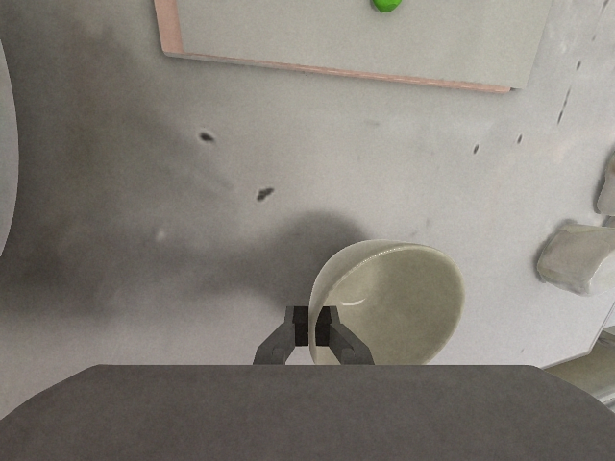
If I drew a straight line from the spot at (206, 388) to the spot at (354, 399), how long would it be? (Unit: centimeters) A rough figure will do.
5 centimeters.

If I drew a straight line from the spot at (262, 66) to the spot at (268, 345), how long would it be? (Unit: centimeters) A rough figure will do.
17 centimeters.

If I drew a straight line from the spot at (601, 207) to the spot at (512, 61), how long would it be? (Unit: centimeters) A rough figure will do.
24 centimeters.

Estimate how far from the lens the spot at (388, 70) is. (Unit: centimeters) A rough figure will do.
13 centimeters.

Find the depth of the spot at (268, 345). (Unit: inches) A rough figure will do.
4 inches.

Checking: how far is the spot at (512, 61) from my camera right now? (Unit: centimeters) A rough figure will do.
15 centimeters.

